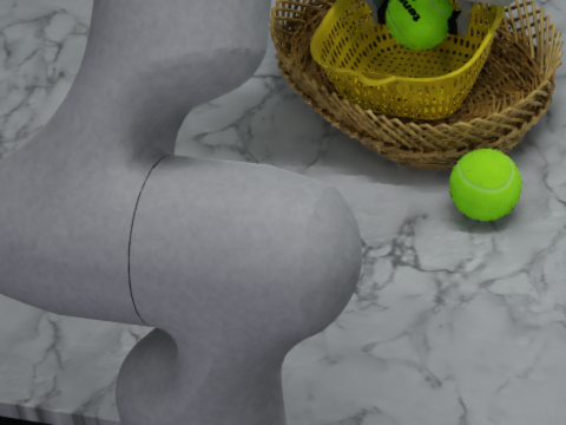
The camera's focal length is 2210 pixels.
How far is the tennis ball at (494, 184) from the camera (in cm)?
190.7
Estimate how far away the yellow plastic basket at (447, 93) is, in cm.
199.0
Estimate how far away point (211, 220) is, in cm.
134.0
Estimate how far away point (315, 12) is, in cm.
213.6
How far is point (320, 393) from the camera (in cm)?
177.9
